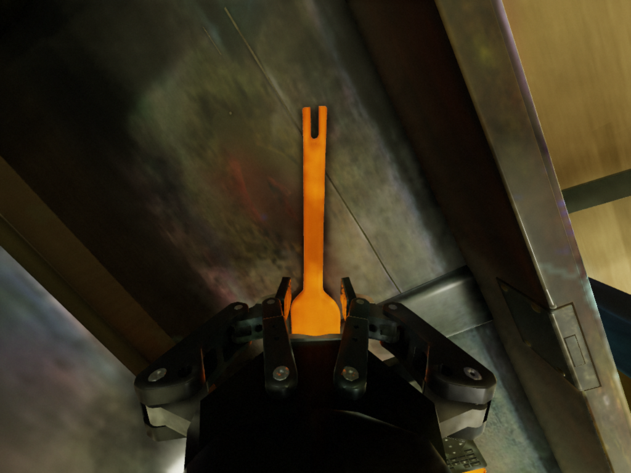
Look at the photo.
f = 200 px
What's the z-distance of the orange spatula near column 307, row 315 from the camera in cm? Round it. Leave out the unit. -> 22
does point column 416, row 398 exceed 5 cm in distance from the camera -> Yep.
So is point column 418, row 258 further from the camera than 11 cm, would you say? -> Yep.
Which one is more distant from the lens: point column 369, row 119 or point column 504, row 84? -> point column 369, row 119
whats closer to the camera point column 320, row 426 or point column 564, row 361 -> point column 320, row 426
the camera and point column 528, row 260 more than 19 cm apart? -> Nope.
